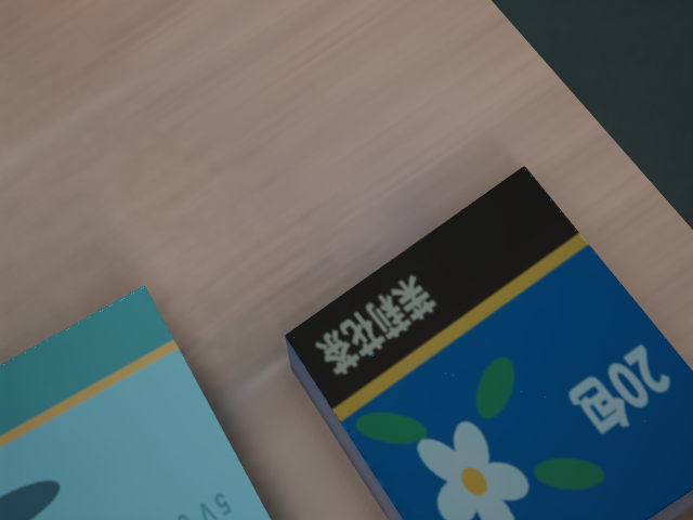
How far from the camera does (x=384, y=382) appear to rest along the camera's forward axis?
96.5 cm

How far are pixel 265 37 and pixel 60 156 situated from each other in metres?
0.099

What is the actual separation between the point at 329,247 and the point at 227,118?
0.070 meters

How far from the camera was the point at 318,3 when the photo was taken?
1.065 meters

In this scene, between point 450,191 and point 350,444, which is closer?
point 350,444

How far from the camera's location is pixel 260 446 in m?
1.012

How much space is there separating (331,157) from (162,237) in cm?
7.7

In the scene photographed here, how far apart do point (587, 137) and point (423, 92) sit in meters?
0.070

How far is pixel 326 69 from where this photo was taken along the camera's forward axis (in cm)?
105.7

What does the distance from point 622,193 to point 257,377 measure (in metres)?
0.167

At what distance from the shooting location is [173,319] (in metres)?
1.028

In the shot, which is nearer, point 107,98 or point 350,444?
point 350,444

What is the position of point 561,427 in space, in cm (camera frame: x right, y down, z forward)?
(8.1, 6.3, 95.9)

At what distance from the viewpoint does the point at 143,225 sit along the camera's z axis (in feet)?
3.409

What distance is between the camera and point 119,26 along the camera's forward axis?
1.064 meters

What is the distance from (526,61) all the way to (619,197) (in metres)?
0.070

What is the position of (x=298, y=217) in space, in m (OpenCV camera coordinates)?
(-0.020, -0.017, 1.039)

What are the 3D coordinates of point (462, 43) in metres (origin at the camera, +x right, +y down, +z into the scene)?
(0.048, -0.090, 1.059)

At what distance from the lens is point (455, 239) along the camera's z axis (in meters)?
0.981

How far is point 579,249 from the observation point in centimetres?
97.8
